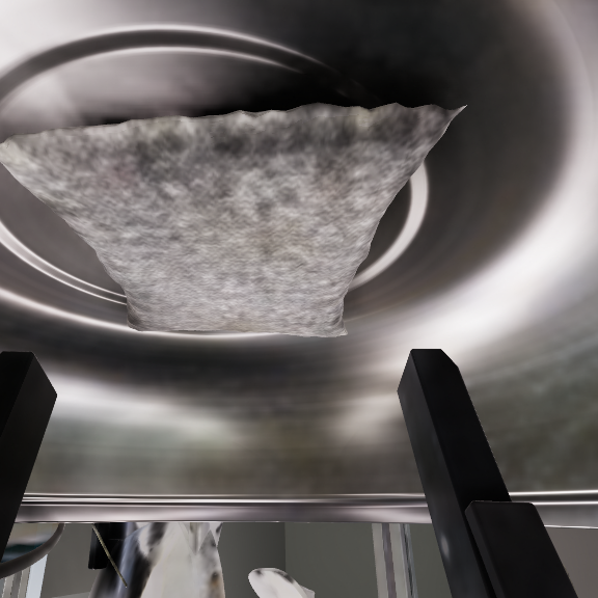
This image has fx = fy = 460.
Operator: In the left-right direction, how far is the spot at pixel [455, 227] from the fingers? Roughly is fine. Don't use digits.
Robot: Seven centimetres right.
Operator: With 2 centimetres more along my pointing direction, would I still be short of the spot at pixel [455, 227]?
Robot: Yep.
Operator: Within 3 centimetres, is the end effector aimed at the spot at pixel [385, 127]?
Robot: Nope.
Operator: Say whether the spot at pixel [396, 328] is less than 8.4 centimetres from the pincer tips.
Robot: Nope.
Operator: How far must you still advance to be level with the spot at pixel [385, 127]? Roughly is fine. Don't use digits.
Robot: Two centimetres.
